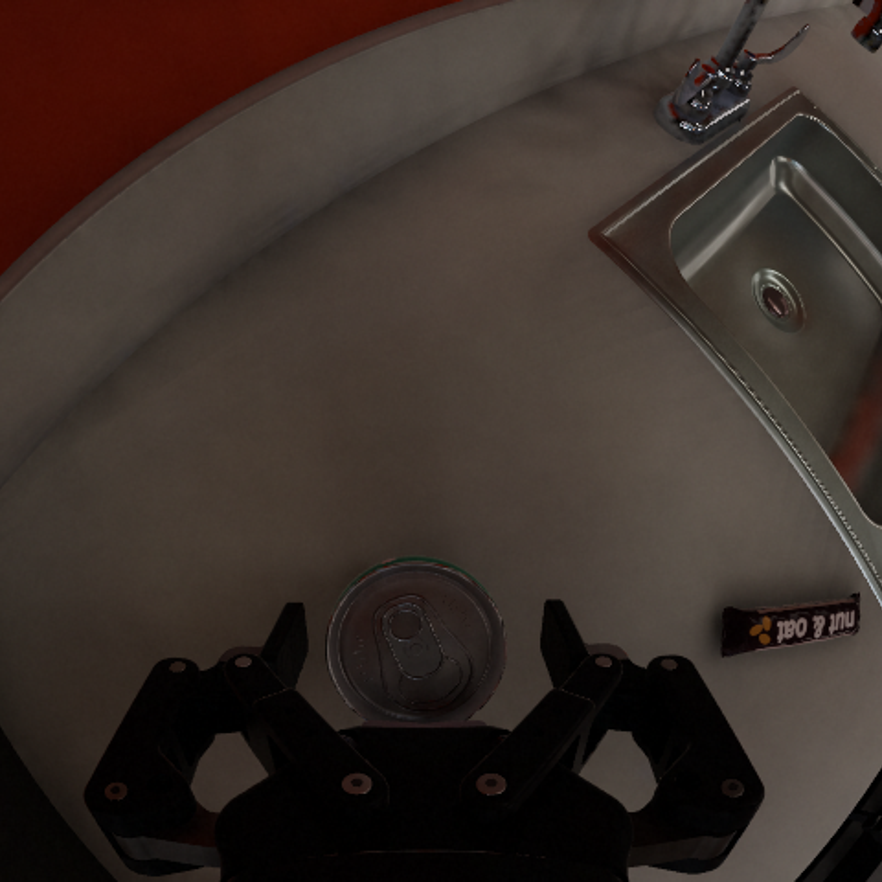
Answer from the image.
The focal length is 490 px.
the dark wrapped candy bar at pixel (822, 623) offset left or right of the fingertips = right 244 millimeters
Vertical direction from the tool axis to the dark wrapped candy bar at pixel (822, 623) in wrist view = down
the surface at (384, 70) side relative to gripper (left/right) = left
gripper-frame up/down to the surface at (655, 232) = up 186 millimeters
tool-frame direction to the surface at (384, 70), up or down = up
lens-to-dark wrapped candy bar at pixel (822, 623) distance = 216 millimeters
